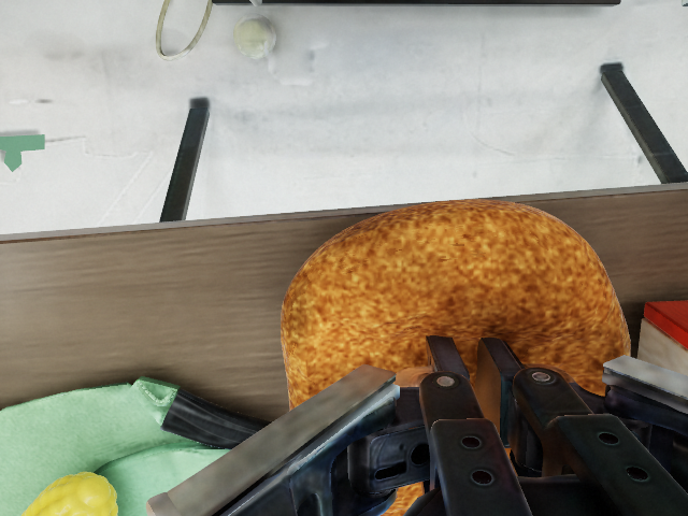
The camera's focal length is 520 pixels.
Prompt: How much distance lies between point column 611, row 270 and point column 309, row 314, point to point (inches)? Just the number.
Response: 5.1

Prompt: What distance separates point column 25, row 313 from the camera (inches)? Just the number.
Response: 8.6

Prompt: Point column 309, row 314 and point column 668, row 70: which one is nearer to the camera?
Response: point column 309, row 314

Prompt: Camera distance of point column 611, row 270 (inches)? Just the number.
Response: 8.1

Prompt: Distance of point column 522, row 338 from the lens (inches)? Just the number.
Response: 5.8

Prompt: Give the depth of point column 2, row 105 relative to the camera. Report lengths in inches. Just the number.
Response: 34.8

